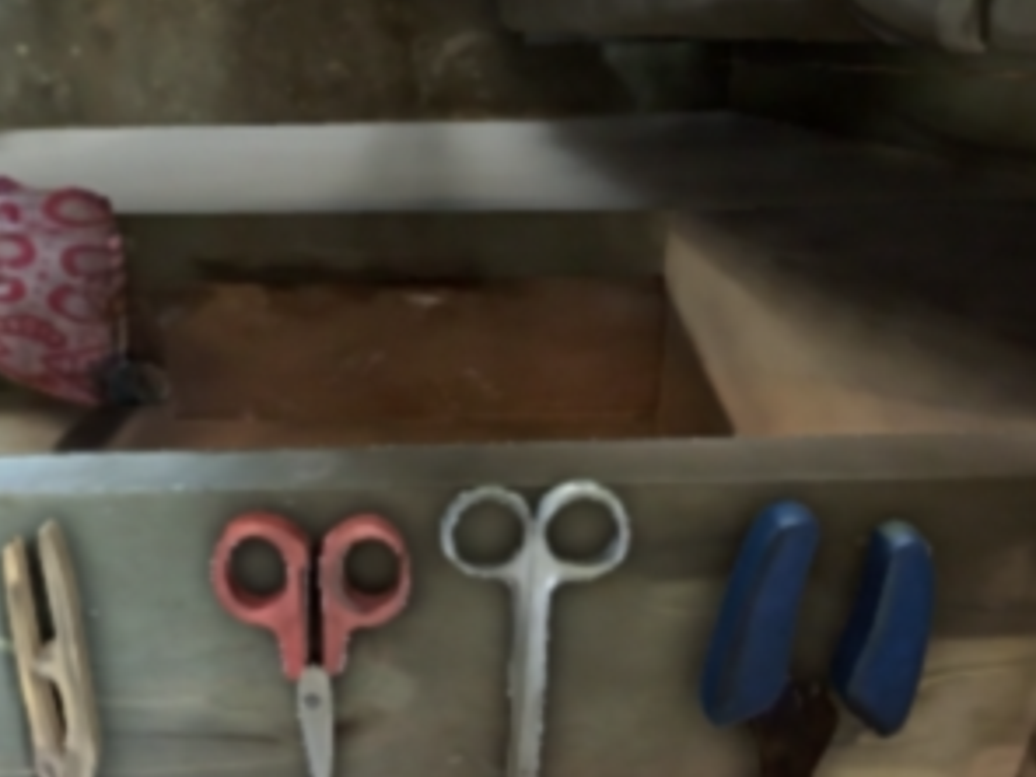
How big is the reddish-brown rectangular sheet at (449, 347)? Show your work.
Physical size ≈ 43.9 cm
Edges: (165, 352), (664, 344)
Size in the image = √((664 − 165)² + (352 − 344)²) = 499 px
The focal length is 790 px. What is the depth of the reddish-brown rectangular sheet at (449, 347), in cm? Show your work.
Distance = focal length × physical size ÷ size in the image = 790 × 43.9 ÷ 499 = 69.5 cm
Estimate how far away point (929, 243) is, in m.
0.541
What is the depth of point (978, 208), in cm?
63.6
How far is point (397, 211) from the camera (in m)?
0.680
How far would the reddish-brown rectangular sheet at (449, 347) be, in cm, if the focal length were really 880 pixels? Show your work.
Distance = focal length × physical size ÷ size in the image = 880 × 43.9 ÷ 499 = 77.4 cm
